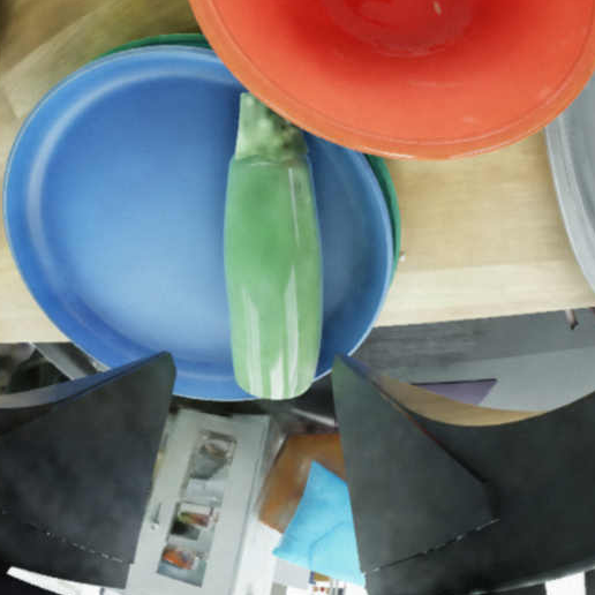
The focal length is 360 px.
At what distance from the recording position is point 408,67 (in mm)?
104

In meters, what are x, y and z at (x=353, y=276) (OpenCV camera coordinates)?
(0.026, -0.010, 0.166)

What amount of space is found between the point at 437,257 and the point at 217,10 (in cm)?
14.6

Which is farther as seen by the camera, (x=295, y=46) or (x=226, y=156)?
(x=226, y=156)

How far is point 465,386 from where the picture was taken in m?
1.468

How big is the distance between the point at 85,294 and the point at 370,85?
0.180 m

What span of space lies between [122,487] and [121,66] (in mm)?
135

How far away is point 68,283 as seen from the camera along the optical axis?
178 millimetres

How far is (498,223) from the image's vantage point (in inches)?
6.00

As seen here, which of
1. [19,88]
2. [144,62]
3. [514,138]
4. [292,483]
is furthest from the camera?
[292,483]

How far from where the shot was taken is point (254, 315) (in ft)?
0.435

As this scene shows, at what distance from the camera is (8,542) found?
3.3cm

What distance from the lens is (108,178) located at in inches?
5.42

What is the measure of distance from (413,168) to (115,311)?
17.4 centimetres

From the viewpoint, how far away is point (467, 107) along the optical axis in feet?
0.298

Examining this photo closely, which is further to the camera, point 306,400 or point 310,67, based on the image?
point 306,400

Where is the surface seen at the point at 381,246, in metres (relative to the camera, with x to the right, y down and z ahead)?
(0.034, -0.021, 0.141)
